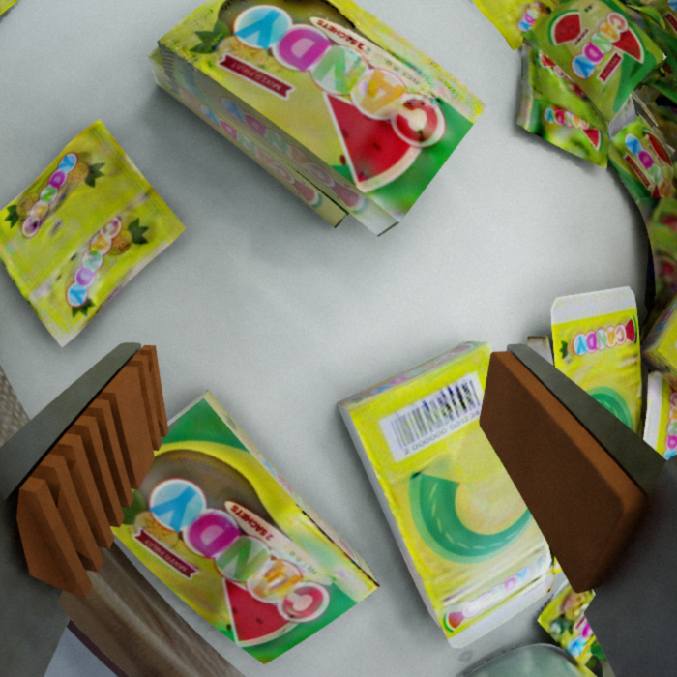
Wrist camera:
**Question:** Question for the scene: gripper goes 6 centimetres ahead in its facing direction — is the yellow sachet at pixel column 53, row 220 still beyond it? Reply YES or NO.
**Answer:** YES.

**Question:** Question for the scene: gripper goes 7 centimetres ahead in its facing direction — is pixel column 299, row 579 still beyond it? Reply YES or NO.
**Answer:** NO.

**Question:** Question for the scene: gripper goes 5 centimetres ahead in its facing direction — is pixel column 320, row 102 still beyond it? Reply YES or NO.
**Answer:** YES.

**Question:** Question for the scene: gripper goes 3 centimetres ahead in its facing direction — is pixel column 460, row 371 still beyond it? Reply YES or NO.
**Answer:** YES.

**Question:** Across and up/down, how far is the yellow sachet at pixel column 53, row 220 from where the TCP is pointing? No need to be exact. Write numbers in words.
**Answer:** Left nine centimetres, then up two centimetres.

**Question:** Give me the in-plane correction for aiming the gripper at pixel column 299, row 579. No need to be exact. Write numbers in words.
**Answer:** Left one centimetre, then down nine centimetres.

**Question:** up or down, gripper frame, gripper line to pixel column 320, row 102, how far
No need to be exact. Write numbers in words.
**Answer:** Up six centimetres.

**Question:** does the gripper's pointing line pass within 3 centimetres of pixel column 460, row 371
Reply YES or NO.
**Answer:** NO.

